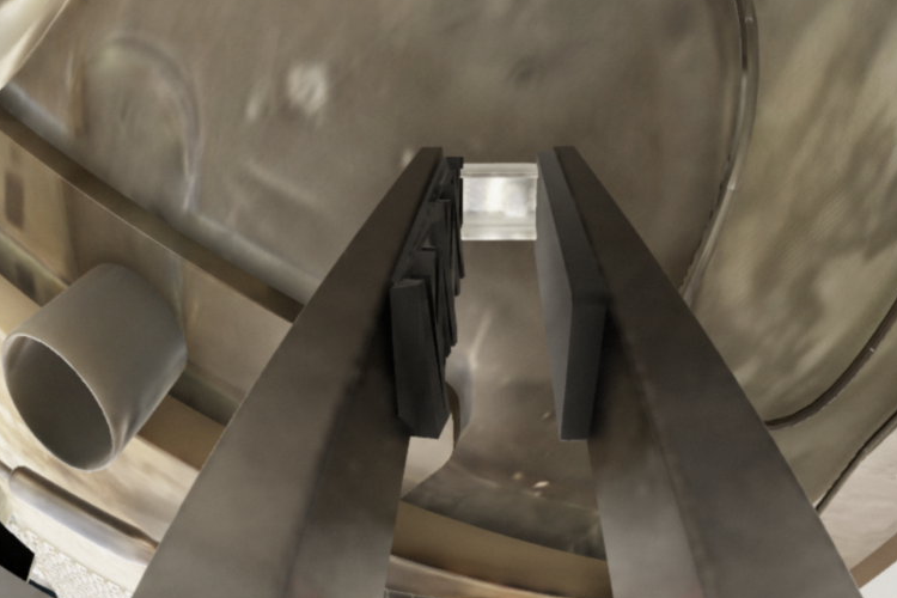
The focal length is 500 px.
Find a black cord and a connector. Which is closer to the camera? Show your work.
Black cord: at (794, 420), depth ≈ 15.4 cm
Connector: at (487, 214), depth ≈ 8.8 cm
Comparison: 8.8 < 15.4
Closer to the camera: connector
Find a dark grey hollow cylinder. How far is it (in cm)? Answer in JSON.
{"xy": [120, 331], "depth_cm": 10.5}
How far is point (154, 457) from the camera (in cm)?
13.0
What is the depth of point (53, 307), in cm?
9.4
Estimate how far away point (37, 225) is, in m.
0.114
